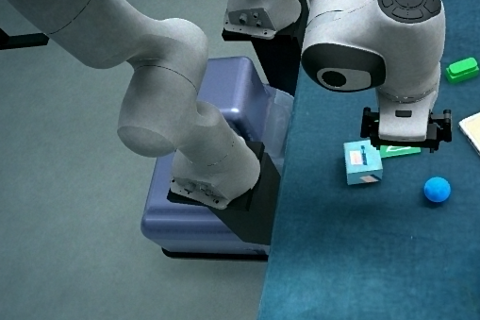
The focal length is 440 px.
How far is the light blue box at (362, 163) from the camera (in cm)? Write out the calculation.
Actual size ≈ 9.0 cm
Edge pixels: (360, 140), (365, 181)
Apparent size = √((365 − 360)² + (181 − 140)²) = 41 px
Distance = focal length × actual size ÷ apparent size = 440 × 9.0 ÷ 41 = 96.6 cm
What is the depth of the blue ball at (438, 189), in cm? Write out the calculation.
Actual size ≈ 5.0 cm
Edge pixels: (424, 189), (450, 189)
Apparent size = 450 − 424 = 26 px
Distance = focal length × actual size ÷ apparent size = 440 × 5.0 ÷ 26 = 84.6 cm
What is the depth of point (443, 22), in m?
0.506
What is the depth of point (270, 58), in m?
1.312
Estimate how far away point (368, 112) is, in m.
0.715
